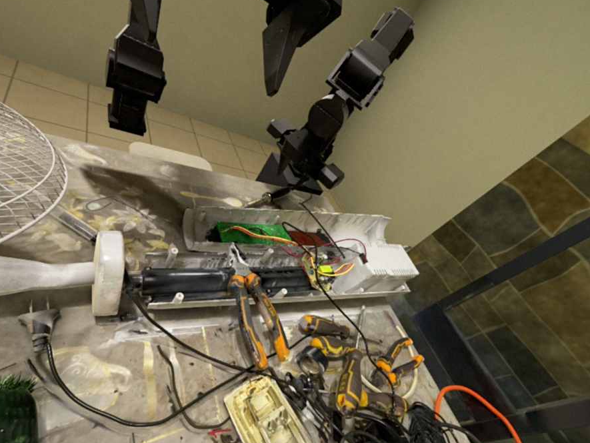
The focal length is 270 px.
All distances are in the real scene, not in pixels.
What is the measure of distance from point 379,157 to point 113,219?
2.320 m

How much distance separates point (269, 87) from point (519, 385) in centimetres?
122.9

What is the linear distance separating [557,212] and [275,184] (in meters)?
0.906

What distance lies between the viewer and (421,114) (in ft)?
7.156

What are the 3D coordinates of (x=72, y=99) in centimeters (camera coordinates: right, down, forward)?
(-132.0, -69.5, 157.6)

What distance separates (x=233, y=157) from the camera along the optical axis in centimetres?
215.1

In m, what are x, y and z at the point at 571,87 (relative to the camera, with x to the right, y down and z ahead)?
(1.451, -0.683, 1.575)

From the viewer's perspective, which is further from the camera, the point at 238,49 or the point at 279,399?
the point at 238,49

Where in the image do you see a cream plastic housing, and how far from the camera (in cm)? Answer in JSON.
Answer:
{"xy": [258, 395], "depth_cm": 30.6}

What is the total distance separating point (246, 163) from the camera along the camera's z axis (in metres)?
2.196

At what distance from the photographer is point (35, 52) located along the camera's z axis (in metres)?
1.561

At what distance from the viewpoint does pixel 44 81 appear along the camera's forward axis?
1.554 m

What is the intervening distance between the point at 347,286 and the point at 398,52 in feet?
1.734

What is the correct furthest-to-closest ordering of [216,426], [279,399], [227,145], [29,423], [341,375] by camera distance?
[227,145] → [341,375] → [279,399] → [216,426] → [29,423]

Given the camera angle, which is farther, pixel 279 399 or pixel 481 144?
pixel 481 144

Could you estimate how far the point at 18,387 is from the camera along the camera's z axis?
0.174m

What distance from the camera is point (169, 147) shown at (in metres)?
1.778

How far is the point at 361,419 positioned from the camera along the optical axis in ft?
1.205
